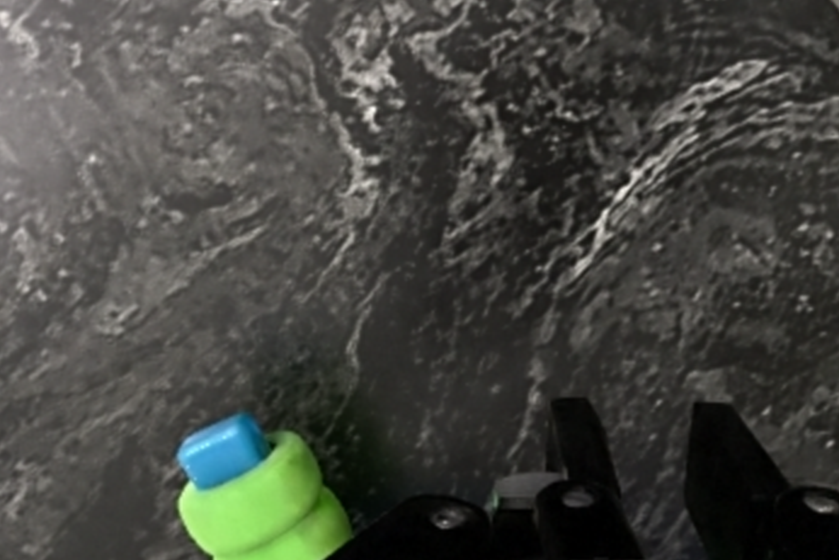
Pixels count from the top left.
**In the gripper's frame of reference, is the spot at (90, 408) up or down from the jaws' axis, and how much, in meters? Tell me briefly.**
Go 0.031 m down.

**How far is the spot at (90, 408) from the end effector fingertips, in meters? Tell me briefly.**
Around 0.171 m, I'd say.

